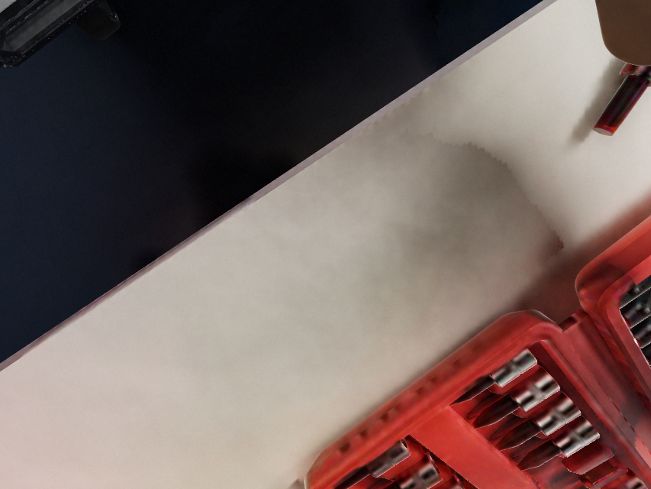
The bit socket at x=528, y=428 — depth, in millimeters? Looks like 170 millimeters.
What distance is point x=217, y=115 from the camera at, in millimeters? Looks like 782 millimeters.
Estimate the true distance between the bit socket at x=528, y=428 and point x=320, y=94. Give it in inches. I get 30.3 inches.
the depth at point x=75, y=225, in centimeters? The camera is 80.4 centimeters from point x=75, y=225.
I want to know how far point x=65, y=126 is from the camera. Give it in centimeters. Looks like 72.8 centimeters.
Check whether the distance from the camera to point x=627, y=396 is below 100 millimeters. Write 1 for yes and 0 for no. 0
